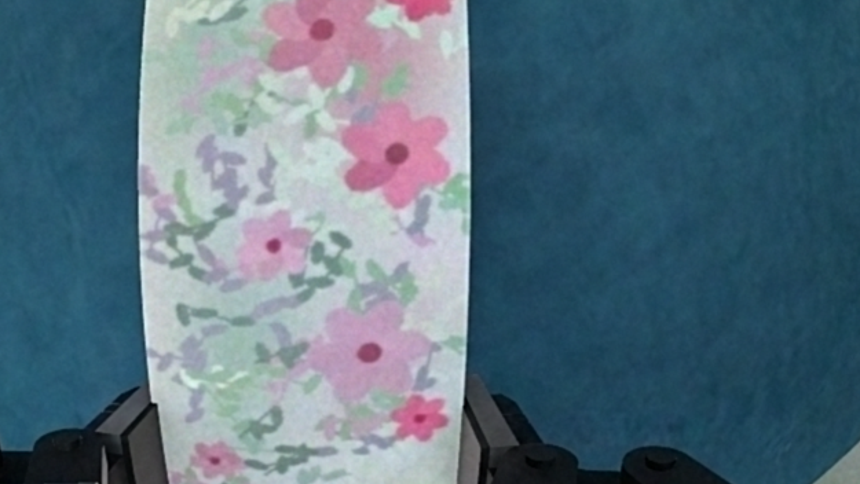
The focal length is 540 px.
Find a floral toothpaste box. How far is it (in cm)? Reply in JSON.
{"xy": [355, 443], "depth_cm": 9.5}
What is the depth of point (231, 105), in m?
0.09
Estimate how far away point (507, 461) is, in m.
0.07
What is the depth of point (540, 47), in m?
0.18
